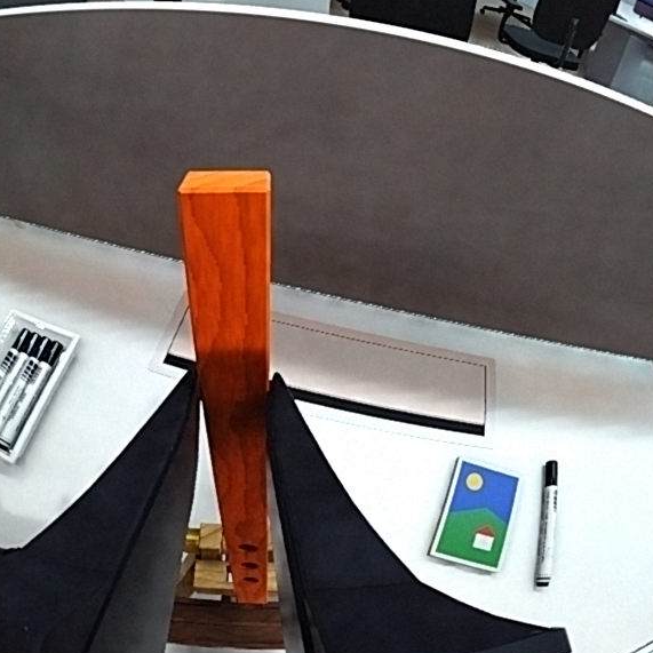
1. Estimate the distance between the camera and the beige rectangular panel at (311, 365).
49.8 centimeters
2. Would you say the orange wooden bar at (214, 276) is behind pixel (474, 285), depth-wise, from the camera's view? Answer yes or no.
no
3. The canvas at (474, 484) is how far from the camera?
43.6 centimeters
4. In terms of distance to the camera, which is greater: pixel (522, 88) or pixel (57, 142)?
pixel (57, 142)
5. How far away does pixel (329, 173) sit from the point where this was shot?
37.7 centimeters
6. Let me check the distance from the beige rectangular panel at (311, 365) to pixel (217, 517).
19.4 centimeters
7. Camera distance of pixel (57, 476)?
38.3 centimeters
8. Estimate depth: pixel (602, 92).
26.4 centimeters
